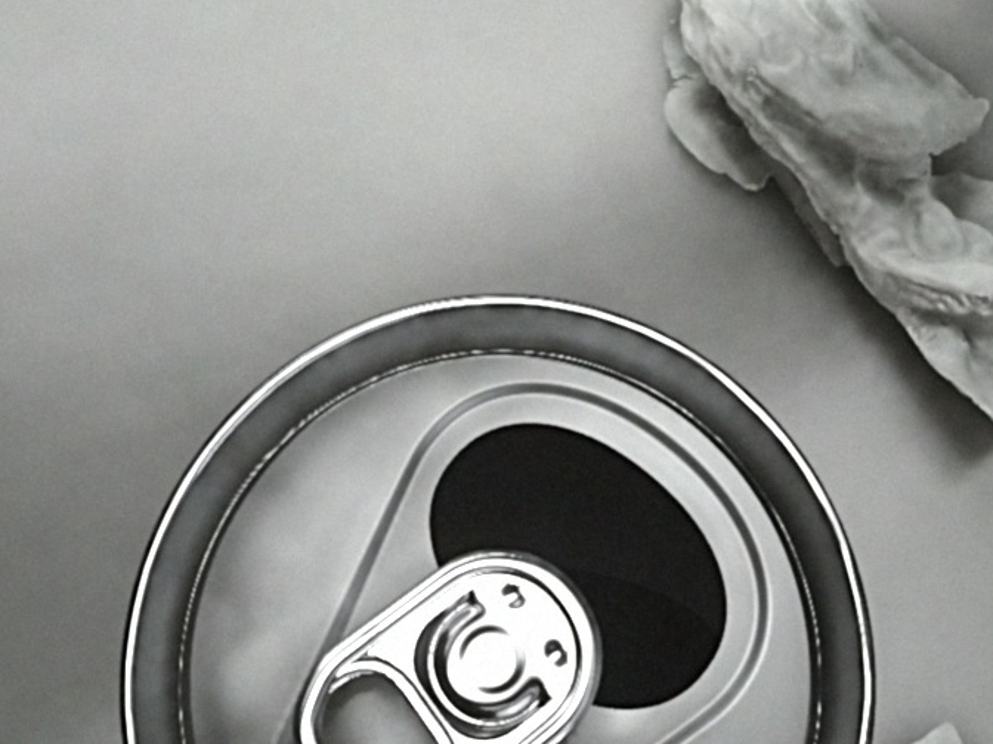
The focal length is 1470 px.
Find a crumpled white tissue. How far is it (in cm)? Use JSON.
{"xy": [949, 260], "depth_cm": 24.1}
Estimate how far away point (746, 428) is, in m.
0.11
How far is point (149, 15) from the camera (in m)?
0.29
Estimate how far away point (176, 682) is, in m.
0.11
